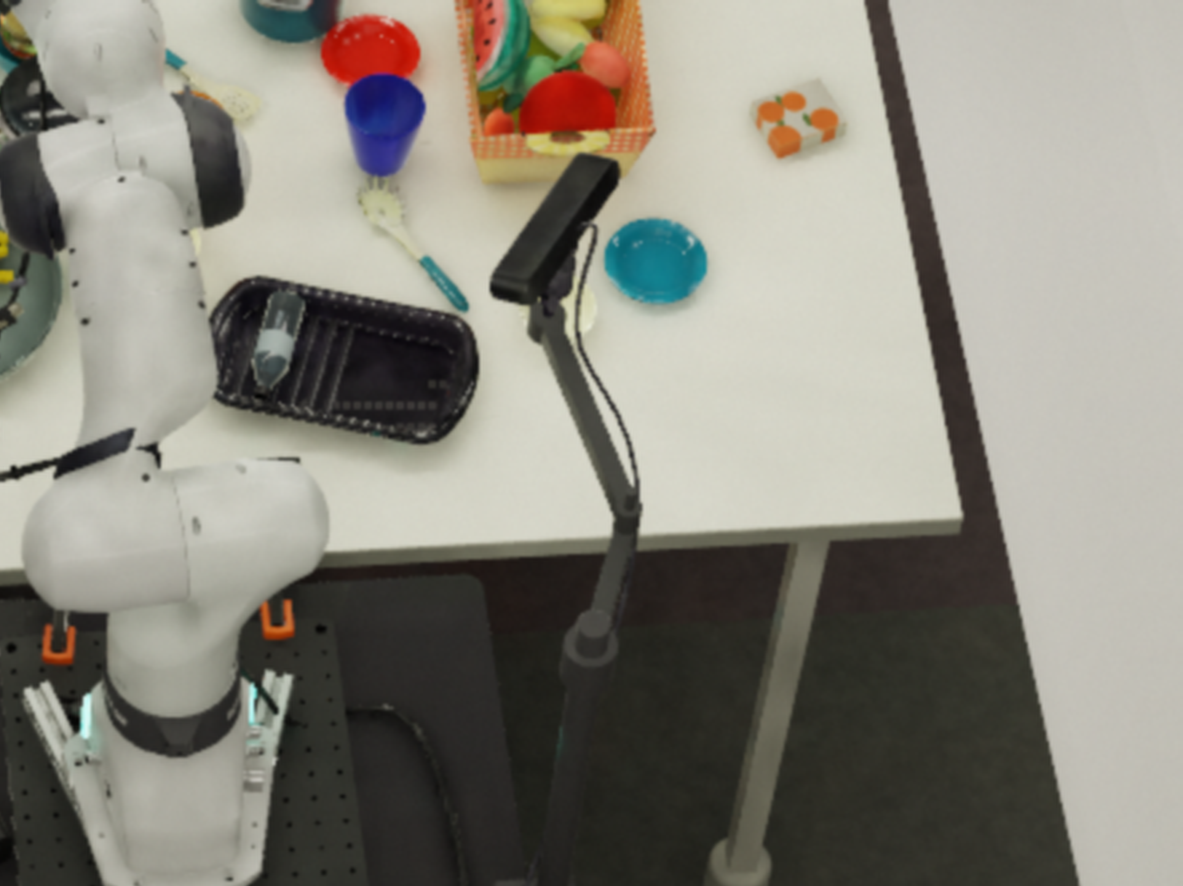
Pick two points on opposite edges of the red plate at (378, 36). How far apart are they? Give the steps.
True span ≈ 9.6 cm
Opposite edges: (321, 57), (417, 39)
Apparent span = sqrt((417 - 321)^2 + (57 - 39)^2) = 98 px
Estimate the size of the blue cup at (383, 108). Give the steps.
True span ≈ 9.5 cm
Opposite edges: (363, 170), (395, 75)
Apparent span = sqrt((395 - 363)^2 + (170 - 75)^2) = 100 px
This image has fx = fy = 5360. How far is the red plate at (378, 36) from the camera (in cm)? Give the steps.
Distance = focal length * true span / apparent span = 5360 * 9.6 / 98 = 525.1 cm
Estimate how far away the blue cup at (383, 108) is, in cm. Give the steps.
Distance = focal length * true span / apparent span = 5360 * 9.5 / 100 = 509.2 cm
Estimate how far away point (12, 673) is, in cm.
479.1
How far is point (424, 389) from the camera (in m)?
5.005
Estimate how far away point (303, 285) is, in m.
5.033
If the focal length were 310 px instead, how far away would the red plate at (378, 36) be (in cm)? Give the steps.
Distance = focal length * true span / apparent span = 310 * 9.6 / 98 = 30.4 cm
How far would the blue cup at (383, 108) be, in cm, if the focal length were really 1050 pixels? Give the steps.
Distance = focal length * true span / apparent span = 1050 * 9.5 / 100 = 99.8 cm
